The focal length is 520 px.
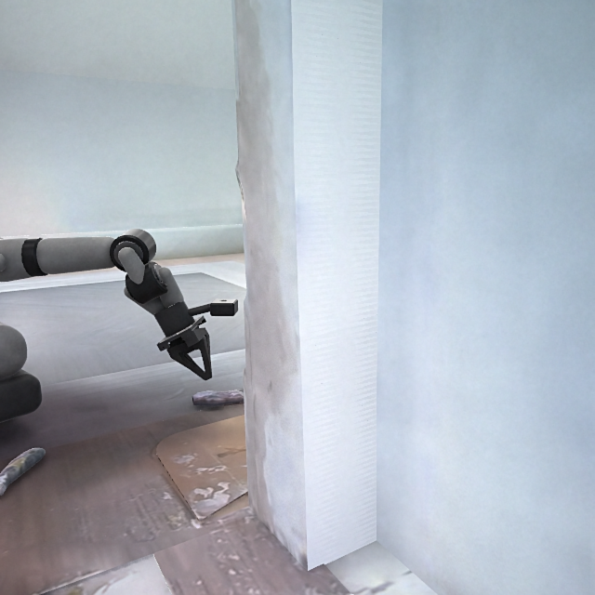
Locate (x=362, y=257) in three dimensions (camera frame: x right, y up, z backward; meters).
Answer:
(0.066, 0.041, -0.525)

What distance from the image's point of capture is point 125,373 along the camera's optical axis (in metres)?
1.155

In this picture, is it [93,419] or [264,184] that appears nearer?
[264,184]

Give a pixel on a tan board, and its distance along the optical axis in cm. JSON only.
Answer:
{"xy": [206, 490], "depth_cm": 69.1}

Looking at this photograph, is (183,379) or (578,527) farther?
(183,379)

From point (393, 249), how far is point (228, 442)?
0.467m

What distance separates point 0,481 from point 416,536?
55.4 cm

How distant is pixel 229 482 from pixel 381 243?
40.2 centimetres

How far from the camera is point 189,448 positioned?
0.805 meters

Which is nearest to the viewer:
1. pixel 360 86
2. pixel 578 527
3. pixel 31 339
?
pixel 578 527

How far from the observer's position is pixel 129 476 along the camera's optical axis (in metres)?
0.735

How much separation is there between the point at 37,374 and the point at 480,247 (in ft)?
3.485

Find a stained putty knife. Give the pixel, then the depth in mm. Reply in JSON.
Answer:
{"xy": [10, 472], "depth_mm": 719}

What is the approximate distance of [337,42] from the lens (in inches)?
18.44

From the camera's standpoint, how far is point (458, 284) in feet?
1.455

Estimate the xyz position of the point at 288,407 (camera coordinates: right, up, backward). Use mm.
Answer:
(-9, -114, -534)

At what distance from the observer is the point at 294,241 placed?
1.587ft

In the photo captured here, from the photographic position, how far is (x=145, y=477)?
2.400 ft

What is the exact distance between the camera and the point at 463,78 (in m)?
0.414
